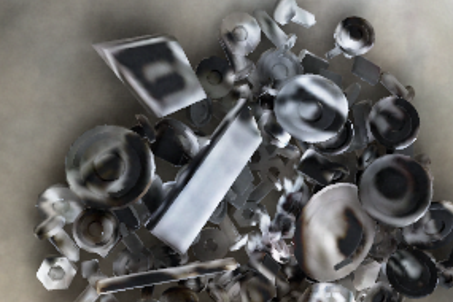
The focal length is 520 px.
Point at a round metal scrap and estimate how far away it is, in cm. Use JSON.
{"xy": [323, 104], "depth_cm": 13.6}
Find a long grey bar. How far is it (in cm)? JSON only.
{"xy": [242, 140], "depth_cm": 13.3}
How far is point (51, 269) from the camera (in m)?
0.123
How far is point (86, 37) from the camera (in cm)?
11.2
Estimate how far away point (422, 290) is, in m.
0.175
